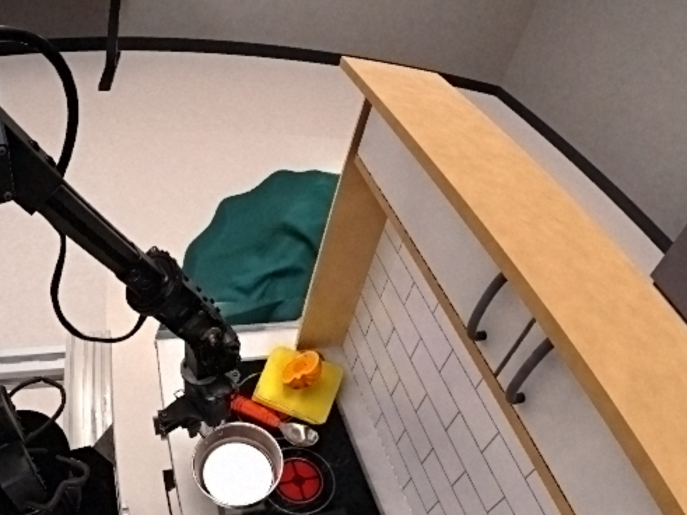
> Work out how far the spoon seen at (301, 431) is from the camera's viewpoint. Answer in inches.
Roughly 23.6 inches.
> What's the distance to the spot at (430, 340) from the camera position (inches)?
Roughly 20.0 inches.
> Find the depth of the silver pot seen at (252, 465). Answer in inches.
Roughly 19.7 inches.
> Report the depth value at the orange halved toy seen at (301, 375). Answer in inches.
Roughly 24.4 inches.
> Calculate the distance from the spoon seen at (301, 431) to the orange halved toy seen at (301, 375). Answer in inches.
Roughly 2.8 inches.
> From where this photo was taken, how far away is the spot at (314, 252) (inches)?
Roughly 62.5 inches.
> How far is the spot at (339, 360) to the silver pot seen at (252, 465) (inches)?
Roughly 9.7 inches.
